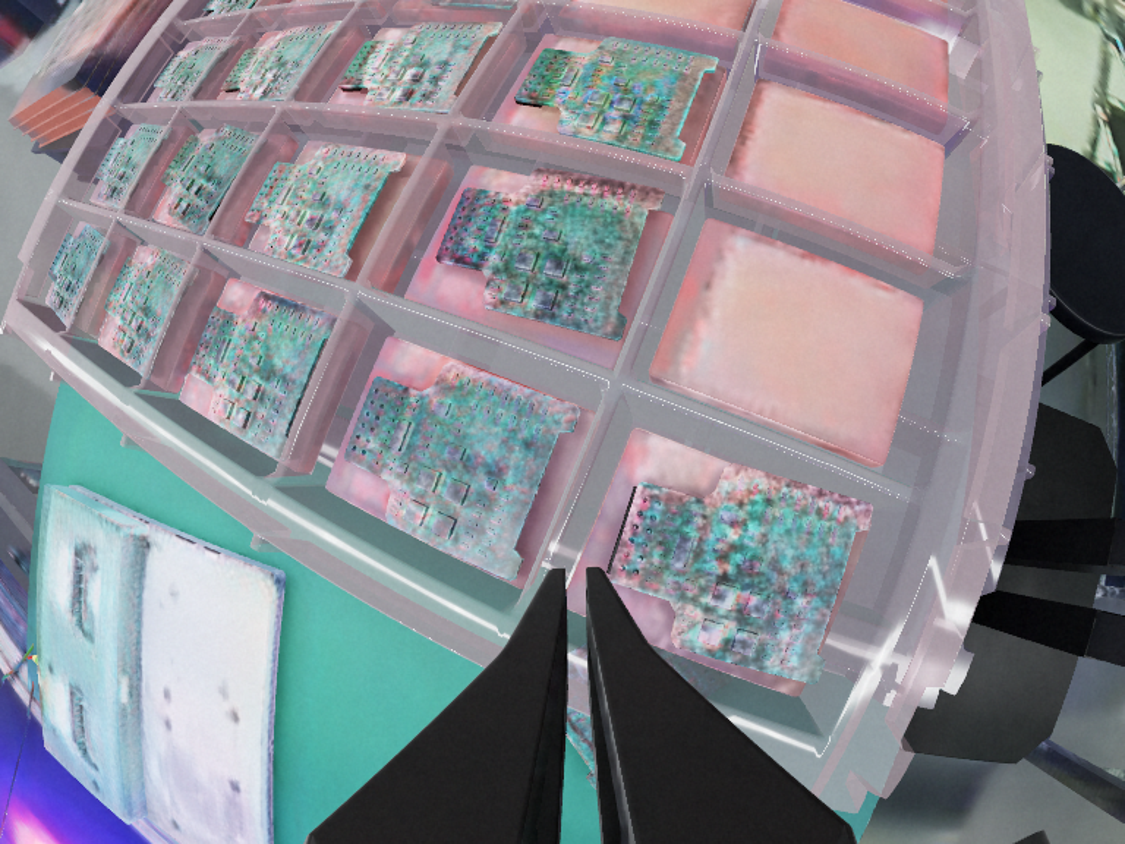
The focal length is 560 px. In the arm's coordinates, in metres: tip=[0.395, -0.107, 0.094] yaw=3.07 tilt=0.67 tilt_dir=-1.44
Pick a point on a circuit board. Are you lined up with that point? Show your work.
Circuit board: at (308, 229)
Where the gripper would land if it went straight down: (602, 567)
Offset right in the picture ≈ -0.108 m
Offset up in the picture ≈ 0.124 m
Picture right, in the arm's axes = (cos(yaw), sin(yaw)) = (cos(3.07), sin(3.07)) = (-0.997, 0.072)
Picture up, in the arm's axes = (-sin(yaw), cos(yaw)) = (-0.072, -0.997)
Move = offset right * picture right + offset up * picture up = -0.108 * (-0.997, 0.072) + 0.124 * (-0.072, -0.997) = (0.099, -0.131) m
Goal = tip + move = (0.395, -0.107) + (0.099, -0.131) = (0.494, -0.238) m
Distance to move = sqrt(0.099^2 + (-0.131)^2) = 0.164 m
Lined up (within 0.02 m)? 0.164 >= 0.02, so no
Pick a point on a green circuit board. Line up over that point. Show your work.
Green circuit board: at (227, 355)
Where the gripper would land if it went straight down: (602, 567)
Offset right in the picture ≈ -0.142 m
Offset up in the picture ≈ 0.076 m
Picture right, in the arm's axes = (cos(yaw), sin(yaw)) = (cos(3.07), sin(3.07)) = (-0.997, 0.072)
Picture up, in the arm's axes = (-sin(yaw), cos(yaw)) = (-0.072, -0.997)
Move = offset right * picture right + offset up * picture up = -0.142 * (-0.997, 0.072) + 0.076 * (-0.072, -0.997) = (0.136, -0.086) m
Goal = tip + move = (0.395, -0.107) + (0.136, -0.086) = (0.531, -0.193) m
Distance to move = sqrt(0.136^2 + (-0.086)^2) = 0.161 m
Lined up before moving (within 0.02 m)? 0.161 >= 0.02, so no
